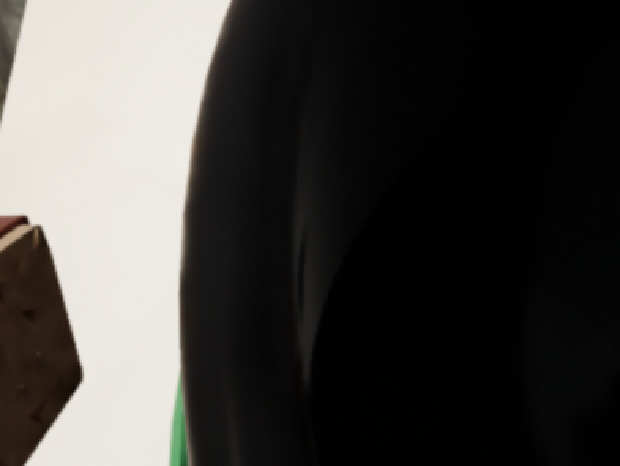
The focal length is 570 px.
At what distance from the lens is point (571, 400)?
27.2 cm

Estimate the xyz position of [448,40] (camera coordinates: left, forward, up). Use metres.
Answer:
(-0.035, 0.144, 0.048)

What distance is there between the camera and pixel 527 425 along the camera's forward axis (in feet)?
0.864

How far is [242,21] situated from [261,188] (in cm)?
2.0

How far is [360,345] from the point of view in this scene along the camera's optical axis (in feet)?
0.888

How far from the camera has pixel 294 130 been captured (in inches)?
2.37

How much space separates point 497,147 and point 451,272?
9.8 centimetres

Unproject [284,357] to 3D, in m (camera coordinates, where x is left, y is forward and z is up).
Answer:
(0.002, 0.048, -0.011)

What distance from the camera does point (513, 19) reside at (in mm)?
156

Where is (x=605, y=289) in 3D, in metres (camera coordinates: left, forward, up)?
(-0.150, 0.273, -0.029)

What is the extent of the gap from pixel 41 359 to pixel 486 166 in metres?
0.188

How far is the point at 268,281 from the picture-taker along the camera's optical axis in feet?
0.163

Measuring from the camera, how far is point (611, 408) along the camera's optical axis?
10.74 inches

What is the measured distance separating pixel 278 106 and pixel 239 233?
0.015 m

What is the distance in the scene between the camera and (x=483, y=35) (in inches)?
6.06

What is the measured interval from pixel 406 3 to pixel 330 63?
1.61 inches

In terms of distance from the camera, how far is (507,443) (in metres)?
0.258
